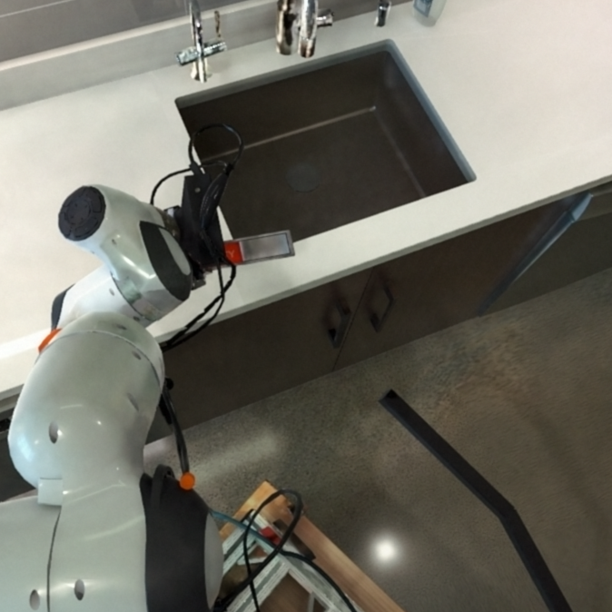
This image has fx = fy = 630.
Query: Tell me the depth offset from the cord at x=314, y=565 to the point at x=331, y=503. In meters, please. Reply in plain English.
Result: The point at x=331, y=503 is farther from the camera than the cord at x=314, y=565 by 0.81 meters.
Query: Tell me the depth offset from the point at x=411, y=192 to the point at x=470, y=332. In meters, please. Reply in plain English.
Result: The point at x=470, y=332 is farther from the camera than the point at x=411, y=192 by 0.55 meters.
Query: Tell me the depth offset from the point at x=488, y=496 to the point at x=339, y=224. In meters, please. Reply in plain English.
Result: The point at x=339, y=224 is farther from the camera than the point at x=488, y=496 by 0.62 meters.
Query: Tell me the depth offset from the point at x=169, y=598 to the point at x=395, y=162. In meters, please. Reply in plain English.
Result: The point at x=395, y=162 is farther from the camera than the point at x=169, y=598 by 1.18 meters.
